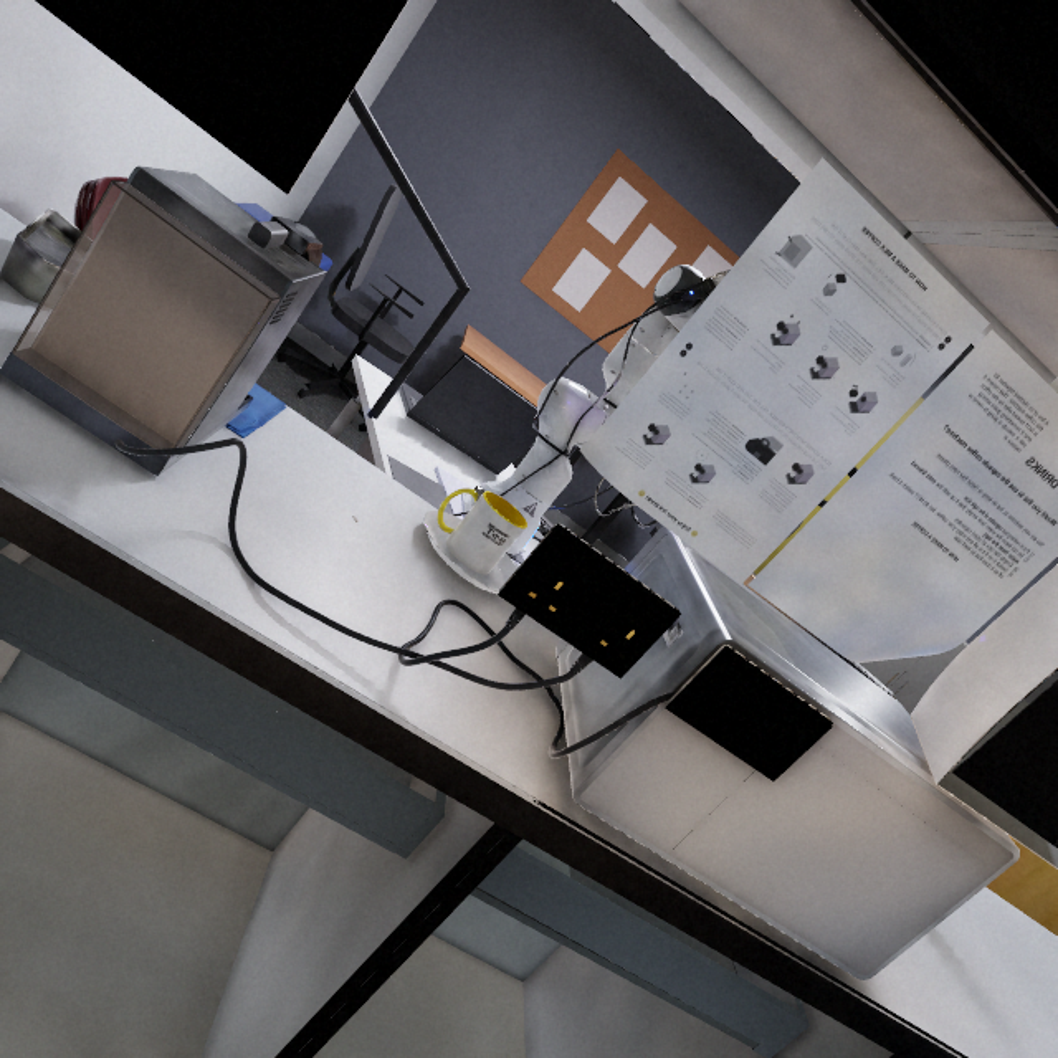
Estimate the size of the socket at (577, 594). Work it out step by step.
True span ≈ 14.5 cm
Opposite edges: (526, 557), (651, 647)
Span in the image = √((651 − 526)² + (647 − 557)²) = 154 px
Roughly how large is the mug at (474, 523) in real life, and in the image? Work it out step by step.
True span ≈ 12.0 cm
Opposite edges: (444, 499), (507, 550)
Span in the image = √((507 − 444)² + (550 − 499)²) = 81 px
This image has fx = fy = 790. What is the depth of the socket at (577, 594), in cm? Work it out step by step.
Depth = focal length × true span / span in the image = 790 × 14.5 / 154 = 74.4 cm
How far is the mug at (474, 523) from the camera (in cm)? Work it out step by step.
Depth = focal length × true span / span in the image = 790 × 12.0 / 81 = 117.0 cm
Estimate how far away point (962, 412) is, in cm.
65.7
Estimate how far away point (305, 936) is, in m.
1.07
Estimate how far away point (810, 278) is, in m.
0.61
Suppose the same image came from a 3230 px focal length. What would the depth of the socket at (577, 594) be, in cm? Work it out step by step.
Depth = focal length × true span / span in the image = 3230 × 14.5 / 154 = 304.1 cm
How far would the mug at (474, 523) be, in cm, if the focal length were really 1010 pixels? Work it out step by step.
Depth = focal length × true span / span in the image = 1010 × 12.0 / 81 = 149.6 cm
